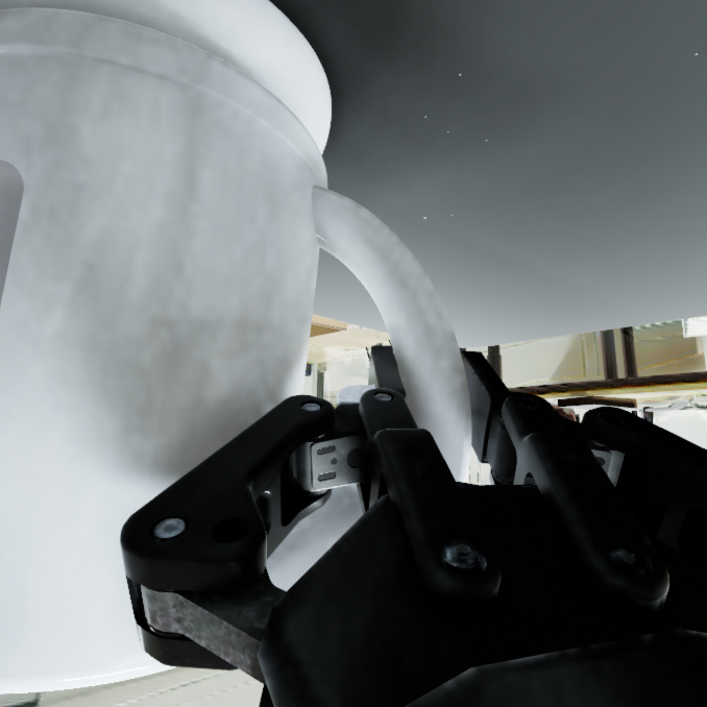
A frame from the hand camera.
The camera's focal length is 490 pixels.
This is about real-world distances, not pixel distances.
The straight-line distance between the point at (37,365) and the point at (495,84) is 176 millimeters.
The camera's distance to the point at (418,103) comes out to 190 millimeters.
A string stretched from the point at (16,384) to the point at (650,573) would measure 120 millimeters.
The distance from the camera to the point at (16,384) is 101 millimeters.
